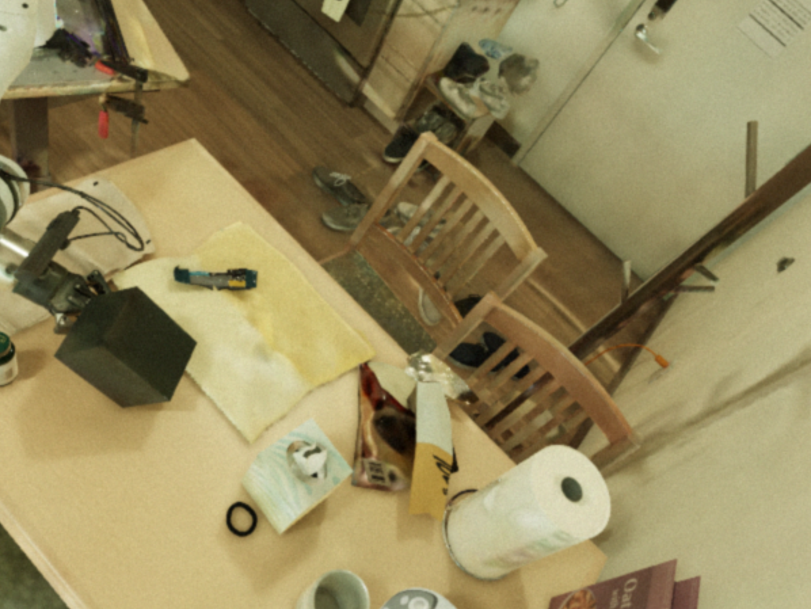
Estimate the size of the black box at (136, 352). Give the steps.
Actual size ≈ 19.0 cm
Opposite edges: (81, 311), (178, 383)
Apparent size = √((178 - 81)² + (383 - 311)²) = 121 px
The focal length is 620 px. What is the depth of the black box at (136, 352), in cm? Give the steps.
Depth = focal length × actual size / apparent size = 620 × 19.0 / 121 = 97.4 cm
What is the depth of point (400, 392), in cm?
125.1
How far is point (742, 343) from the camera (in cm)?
178.0
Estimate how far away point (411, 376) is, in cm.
129.5
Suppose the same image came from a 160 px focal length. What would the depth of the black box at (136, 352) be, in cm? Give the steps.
Depth = focal length × actual size / apparent size = 160 × 19.0 / 121 = 25.1 cm
